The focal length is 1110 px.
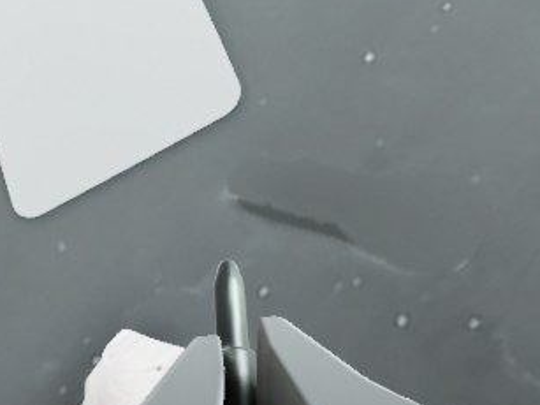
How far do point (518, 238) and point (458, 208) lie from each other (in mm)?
16

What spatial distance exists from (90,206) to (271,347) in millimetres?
193

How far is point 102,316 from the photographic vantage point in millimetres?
278

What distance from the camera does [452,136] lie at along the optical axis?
0.895 feet

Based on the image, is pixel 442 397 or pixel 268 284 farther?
pixel 268 284

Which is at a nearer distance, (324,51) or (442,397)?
(442,397)

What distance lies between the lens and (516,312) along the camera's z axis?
24.3 centimetres

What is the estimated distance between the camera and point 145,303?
0.276m

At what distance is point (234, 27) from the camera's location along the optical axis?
12.50 inches

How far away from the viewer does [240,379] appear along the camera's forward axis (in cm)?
13.5

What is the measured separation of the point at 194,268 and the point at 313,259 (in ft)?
0.102

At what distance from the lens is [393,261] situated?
0.259 meters

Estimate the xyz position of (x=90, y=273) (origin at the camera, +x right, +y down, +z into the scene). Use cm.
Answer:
(-4.7, 1.8, 28.6)

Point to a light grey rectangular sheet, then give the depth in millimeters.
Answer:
(106,20), 333 millimeters

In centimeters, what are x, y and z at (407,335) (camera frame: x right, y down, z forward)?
(3.0, 2.9, 24.8)

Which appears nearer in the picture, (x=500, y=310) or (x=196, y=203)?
(x=500, y=310)

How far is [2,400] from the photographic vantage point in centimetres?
27.4

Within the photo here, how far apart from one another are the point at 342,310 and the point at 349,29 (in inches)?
3.36
